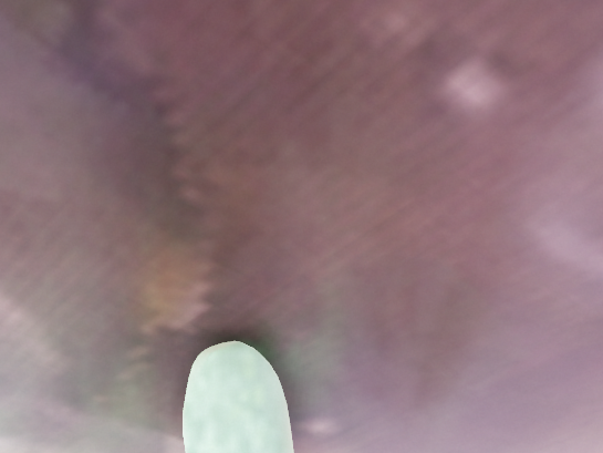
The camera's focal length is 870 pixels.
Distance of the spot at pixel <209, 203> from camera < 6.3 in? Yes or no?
Yes

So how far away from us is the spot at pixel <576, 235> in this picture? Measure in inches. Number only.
2.7

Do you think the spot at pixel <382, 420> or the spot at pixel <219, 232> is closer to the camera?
spot at pixel <219, 232>

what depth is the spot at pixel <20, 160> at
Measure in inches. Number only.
2.5

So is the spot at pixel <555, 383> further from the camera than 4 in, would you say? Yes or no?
No

